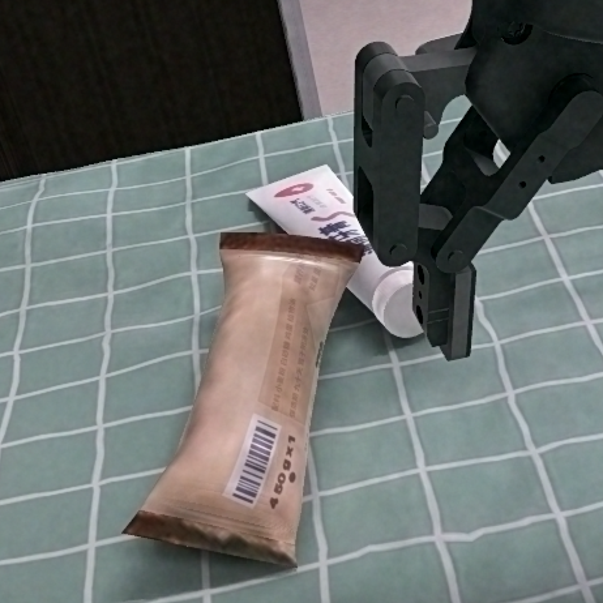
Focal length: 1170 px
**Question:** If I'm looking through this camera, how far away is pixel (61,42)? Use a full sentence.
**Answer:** The image puts pixel (61,42) at a depth of 1.445m.

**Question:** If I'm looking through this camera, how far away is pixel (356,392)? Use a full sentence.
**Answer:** Seen from the camera, pixel (356,392) lies at a depth of 0.551m.

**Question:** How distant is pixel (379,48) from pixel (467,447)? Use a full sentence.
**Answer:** The distance from pixel (467,447) to pixel (379,48) is 0.236m.

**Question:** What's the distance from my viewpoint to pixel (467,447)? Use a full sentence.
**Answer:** In this image, the depth of pixel (467,447) is roughly 0.505m.

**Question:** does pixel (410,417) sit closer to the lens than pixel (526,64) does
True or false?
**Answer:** False

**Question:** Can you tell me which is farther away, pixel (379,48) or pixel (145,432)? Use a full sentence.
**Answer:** For pixel (379,48) versus pixel (145,432), the deeper object is pixel (145,432).

